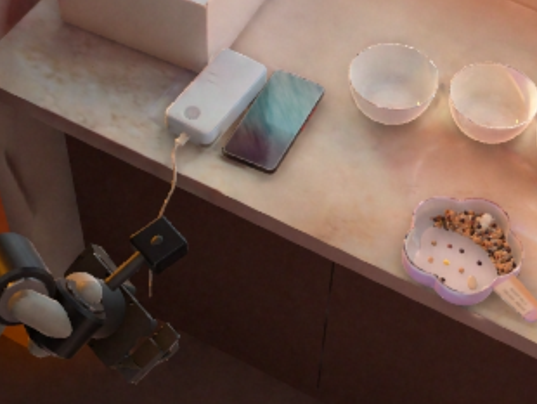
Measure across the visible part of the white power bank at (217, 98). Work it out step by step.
Physical span ≈ 7.7 cm
Endpoints: (194, 78), (237, 116)
Apparent span = √((237 - 194)² + (116 - 78)²) = 57 px
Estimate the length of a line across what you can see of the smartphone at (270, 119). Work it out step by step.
Physical span ≈ 7.9 cm
Endpoints: (249, 105), (297, 137)
Apparent span = √((297 - 249)² + (137 - 105)²) = 58 px
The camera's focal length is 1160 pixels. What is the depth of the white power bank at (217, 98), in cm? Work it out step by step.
Distance = focal length × physical span / apparent span = 1160 × 7.7 / 57 = 156.7 cm
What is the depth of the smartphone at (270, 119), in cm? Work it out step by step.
Distance = focal length × physical span / apparent span = 1160 × 7.9 / 58 = 158.0 cm
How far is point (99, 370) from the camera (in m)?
2.145
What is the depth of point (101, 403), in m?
2.108
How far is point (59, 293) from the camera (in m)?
1.007
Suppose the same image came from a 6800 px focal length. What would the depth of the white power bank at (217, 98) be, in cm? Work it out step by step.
Distance = focal length × physical span / apparent span = 6800 × 7.7 / 57 = 918.6 cm
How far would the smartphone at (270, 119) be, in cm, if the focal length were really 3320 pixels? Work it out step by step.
Distance = focal length × physical span / apparent span = 3320 × 7.9 / 58 = 452.2 cm
